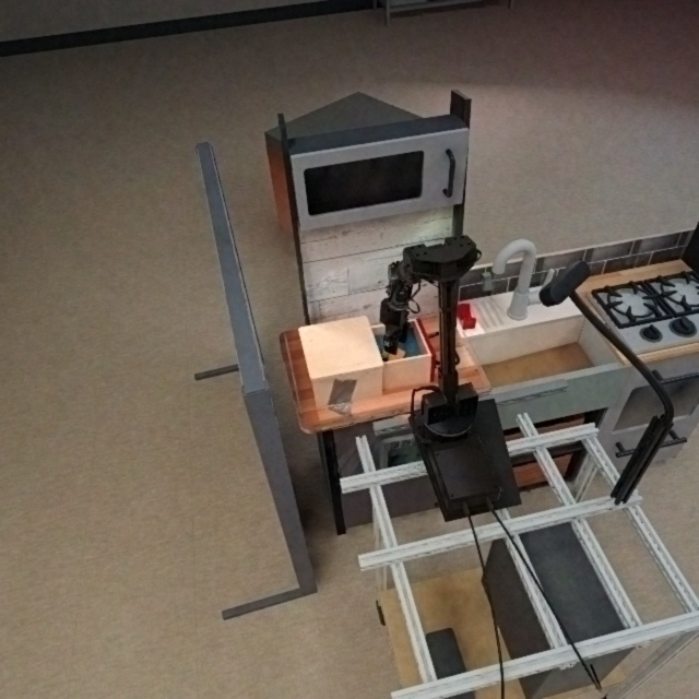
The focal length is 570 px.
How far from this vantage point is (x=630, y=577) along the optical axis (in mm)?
1459

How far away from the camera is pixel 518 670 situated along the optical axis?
0.803 m

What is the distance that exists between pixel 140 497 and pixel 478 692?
1061mm

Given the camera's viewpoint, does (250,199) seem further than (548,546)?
Yes

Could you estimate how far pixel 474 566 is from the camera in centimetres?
149.9

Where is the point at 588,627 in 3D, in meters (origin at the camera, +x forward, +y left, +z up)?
(0.971, -0.404, -0.471)

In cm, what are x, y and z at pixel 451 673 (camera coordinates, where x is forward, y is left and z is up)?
(114.4, -20.4, -64.6)

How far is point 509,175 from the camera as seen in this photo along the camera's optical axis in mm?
2816

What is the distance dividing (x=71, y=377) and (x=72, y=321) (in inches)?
12.07

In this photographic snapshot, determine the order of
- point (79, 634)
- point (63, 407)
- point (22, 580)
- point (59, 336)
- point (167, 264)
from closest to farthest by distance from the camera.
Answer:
point (79, 634), point (22, 580), point (63, 407), point (59, 336), point (167, 264)

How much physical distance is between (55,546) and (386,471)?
1.102 meters

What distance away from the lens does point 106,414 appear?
191.4 cm

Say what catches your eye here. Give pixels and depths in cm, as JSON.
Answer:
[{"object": "tap spout", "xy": [497, 267], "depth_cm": 122.4}, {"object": "microwave door", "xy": [397, 187], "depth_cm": 105.9}, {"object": "light wooden drawer cabinet", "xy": [339, 344], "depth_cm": 119.8}]

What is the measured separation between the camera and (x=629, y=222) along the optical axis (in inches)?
98.36

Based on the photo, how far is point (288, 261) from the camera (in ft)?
7.985

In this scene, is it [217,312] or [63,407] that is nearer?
[63,407]

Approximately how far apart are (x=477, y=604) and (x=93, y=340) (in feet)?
5.419

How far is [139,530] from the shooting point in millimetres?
1619
